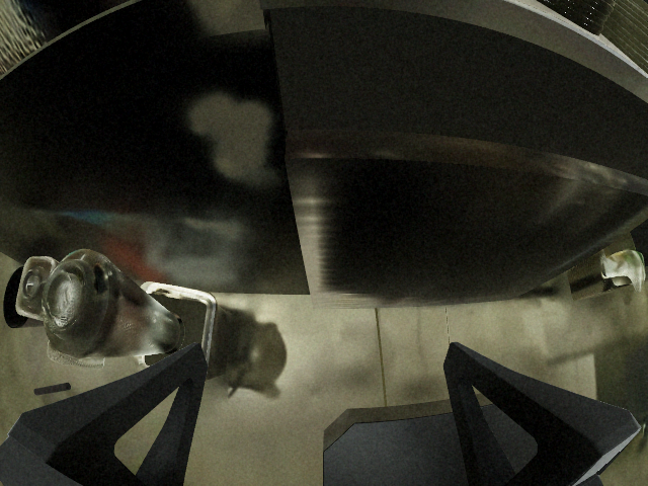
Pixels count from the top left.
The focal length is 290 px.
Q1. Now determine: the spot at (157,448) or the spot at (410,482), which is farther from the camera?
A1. The spot at (410,482)

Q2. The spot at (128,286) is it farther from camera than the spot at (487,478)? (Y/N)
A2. Y

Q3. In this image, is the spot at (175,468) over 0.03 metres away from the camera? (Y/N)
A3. Y

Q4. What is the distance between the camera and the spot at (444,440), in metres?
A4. 0.456 metres

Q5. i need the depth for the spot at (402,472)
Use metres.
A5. 0.432 metres

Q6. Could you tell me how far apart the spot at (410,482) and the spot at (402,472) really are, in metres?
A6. 0.033 metres

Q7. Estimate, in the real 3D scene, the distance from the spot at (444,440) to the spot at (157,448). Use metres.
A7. 0.593 metres

